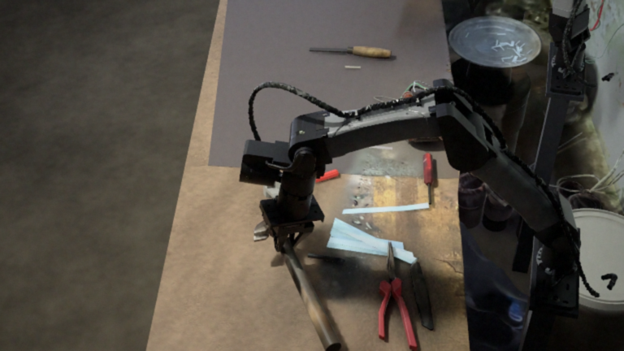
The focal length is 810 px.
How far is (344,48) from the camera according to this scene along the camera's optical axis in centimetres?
200.7

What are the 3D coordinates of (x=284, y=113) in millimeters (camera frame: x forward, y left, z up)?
(1830, 61, 140)

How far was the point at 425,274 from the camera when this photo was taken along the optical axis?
1.486 metres

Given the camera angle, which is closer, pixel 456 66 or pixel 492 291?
pixel 492 291

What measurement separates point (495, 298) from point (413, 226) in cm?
78.0

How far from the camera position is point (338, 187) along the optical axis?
65.17 inches

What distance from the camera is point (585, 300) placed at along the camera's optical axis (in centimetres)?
176.6

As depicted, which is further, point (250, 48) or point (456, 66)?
point (456, 66)

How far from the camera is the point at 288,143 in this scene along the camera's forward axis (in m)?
1.340

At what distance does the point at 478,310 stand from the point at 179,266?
0.997 meters

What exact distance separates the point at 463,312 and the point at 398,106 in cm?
40.8

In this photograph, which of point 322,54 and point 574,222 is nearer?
point 574,222

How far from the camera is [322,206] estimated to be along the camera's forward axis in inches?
63.64

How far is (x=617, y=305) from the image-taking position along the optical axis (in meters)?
1.754

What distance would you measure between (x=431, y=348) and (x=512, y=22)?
146.3cm

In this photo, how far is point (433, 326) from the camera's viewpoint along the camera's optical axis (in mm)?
1397

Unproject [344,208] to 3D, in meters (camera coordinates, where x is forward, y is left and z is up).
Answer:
(1.612, -0.065, -0.065)
